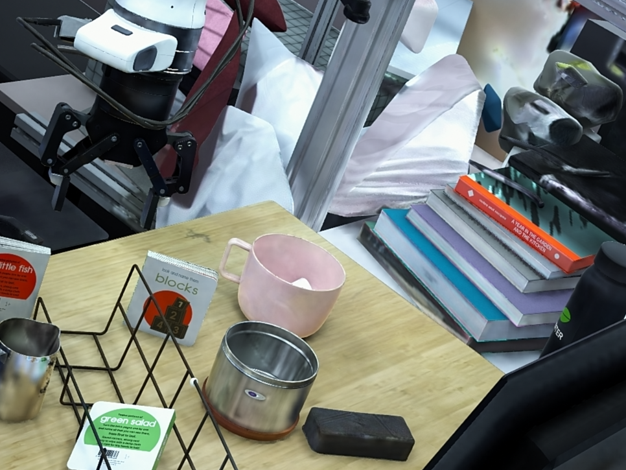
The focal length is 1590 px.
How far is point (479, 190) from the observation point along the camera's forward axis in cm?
234.0

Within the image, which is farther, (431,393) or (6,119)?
(6,119)

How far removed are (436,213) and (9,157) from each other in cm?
63.6

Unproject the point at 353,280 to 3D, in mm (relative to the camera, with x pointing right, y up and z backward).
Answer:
(56, -63, -2199)

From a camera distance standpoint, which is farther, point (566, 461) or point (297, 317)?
point (297, 317)

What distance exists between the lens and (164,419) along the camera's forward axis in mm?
1670

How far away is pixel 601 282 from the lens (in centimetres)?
214.3

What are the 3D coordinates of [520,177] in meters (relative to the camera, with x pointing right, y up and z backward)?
(0.319, 0.087, -2.434)

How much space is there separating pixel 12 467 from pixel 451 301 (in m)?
0.831

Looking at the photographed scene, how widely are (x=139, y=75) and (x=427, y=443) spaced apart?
0.653 m

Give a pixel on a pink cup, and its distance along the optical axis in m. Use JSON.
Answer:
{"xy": [292, 255], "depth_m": 2.065}

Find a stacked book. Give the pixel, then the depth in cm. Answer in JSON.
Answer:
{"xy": [545, 309], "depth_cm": 223.6}

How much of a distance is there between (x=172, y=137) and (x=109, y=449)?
334 mm

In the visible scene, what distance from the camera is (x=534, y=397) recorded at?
47.88 inches

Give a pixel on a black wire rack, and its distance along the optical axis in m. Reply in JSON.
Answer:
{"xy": [67, 388], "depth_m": 1.748}

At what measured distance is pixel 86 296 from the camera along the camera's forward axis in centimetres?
192.7

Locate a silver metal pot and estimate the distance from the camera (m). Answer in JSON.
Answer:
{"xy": [260, 408], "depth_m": 1.771}

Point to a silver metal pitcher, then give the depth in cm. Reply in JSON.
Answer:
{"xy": [13, 371], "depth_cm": 164.0}

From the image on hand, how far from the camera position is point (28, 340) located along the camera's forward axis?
1.703 meters

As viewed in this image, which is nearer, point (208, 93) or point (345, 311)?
point (345, 311)

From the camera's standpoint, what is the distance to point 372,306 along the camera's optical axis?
84.84 inches

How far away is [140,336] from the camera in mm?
1895
